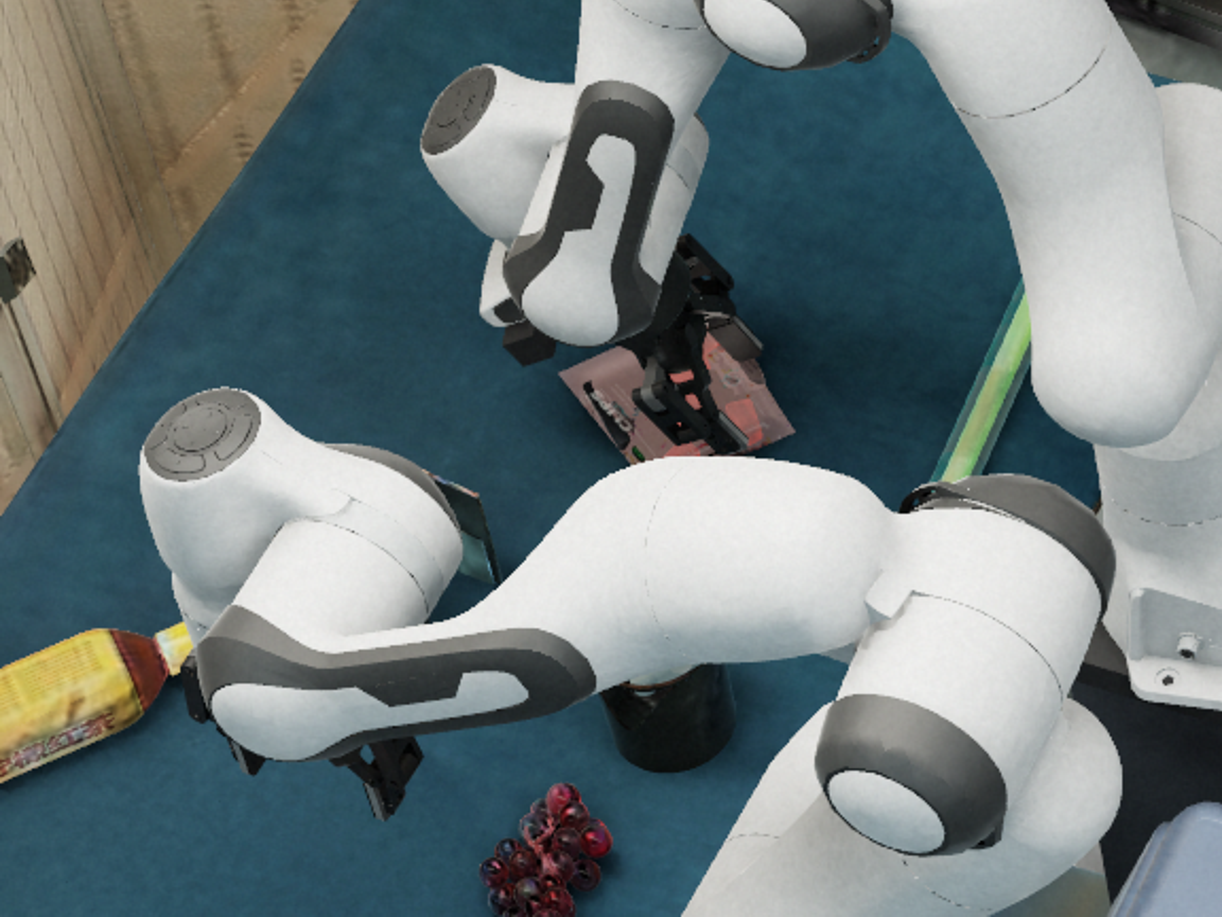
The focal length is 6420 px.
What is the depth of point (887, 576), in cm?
337.2
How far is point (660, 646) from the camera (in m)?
3.41
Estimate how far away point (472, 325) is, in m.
4.45
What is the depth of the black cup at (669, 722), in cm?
419.6
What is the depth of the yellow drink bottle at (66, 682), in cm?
421.9
